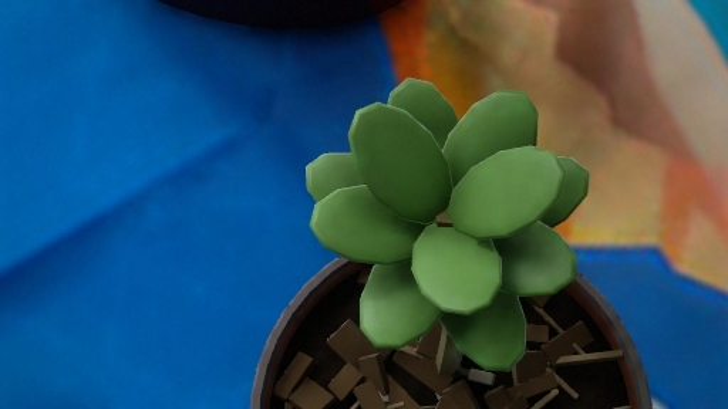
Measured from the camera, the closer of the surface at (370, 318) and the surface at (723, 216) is the surface at (370, 318).
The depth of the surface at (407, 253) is 29.1 centimeters.
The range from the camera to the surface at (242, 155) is 47.1 centimeters.
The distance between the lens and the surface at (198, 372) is 44.6 centimeters.
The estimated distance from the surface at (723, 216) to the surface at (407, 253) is 20.7 centimeters.
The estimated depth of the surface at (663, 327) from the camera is 44.5 centimeters.
